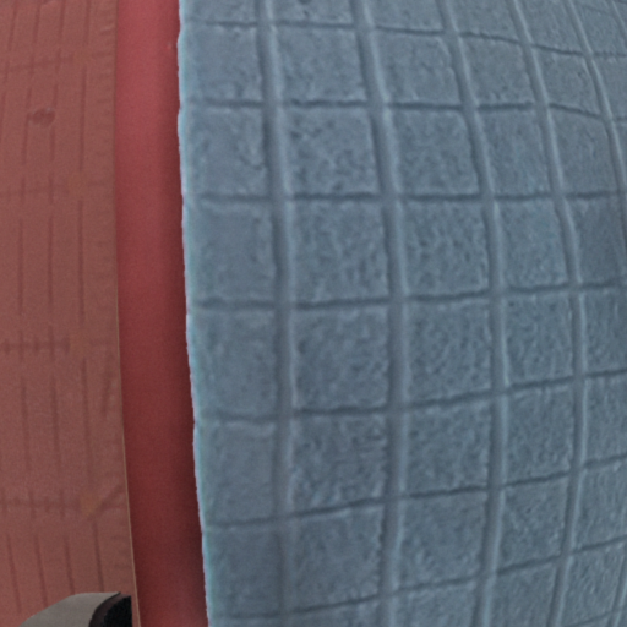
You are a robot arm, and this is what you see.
How far from the camera would you say the spot at pixel (x=519, y=336) is? Roughly is fine.
Answer: Close to 16 cm.
From the camera, how far is the spot at pixel (x=626, y=530)? Roughly is fine.
Answer: It's roughly 16 cm from the lens.
Which one is more in the foreground, the spot at pixel (x=566, y=1) or the spot at pixel (x=363, y=551)?
Answer: The spot at pixel (x=363, y=551) is closer.
